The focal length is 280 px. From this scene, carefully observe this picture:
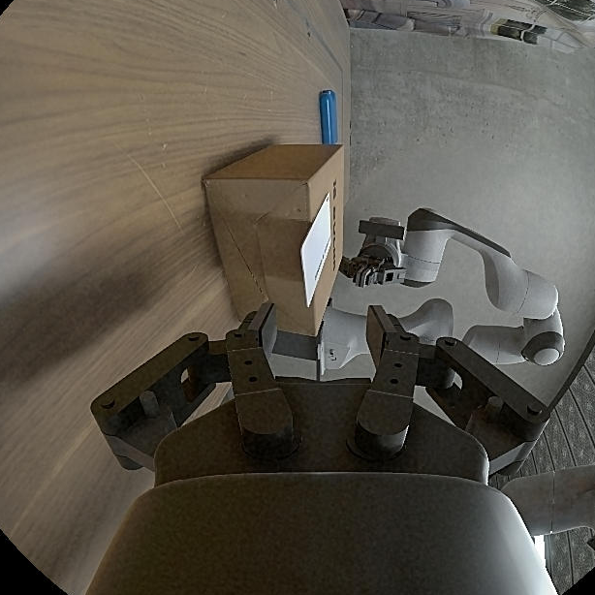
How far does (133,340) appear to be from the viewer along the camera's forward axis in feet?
0.503

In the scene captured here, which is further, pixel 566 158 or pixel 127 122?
pixel 566 158

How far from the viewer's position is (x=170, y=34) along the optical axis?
0.111 meters

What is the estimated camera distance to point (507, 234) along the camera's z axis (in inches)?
37.54

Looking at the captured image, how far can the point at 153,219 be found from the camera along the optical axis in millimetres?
156

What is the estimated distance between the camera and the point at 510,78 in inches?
24.40

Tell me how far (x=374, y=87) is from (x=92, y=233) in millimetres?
1129

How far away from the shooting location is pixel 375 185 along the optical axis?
104.3 cm

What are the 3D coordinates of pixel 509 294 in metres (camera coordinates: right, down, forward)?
(0.455, 0.003, 0.483)

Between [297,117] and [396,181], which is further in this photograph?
[396,181]

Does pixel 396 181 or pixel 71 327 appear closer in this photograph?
pixel 71 327

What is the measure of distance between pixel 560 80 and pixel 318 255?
1.393 meters

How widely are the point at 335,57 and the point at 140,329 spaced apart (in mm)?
804

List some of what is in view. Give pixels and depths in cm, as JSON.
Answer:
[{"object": "white card", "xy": [318, 244], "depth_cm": 21.0}]

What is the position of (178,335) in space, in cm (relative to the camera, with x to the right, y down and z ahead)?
(-9.0, 3.0, 19.9)

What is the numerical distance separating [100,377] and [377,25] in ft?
3.940

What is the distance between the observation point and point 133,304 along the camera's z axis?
15.1cm

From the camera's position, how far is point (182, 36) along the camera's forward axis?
121 millimetres
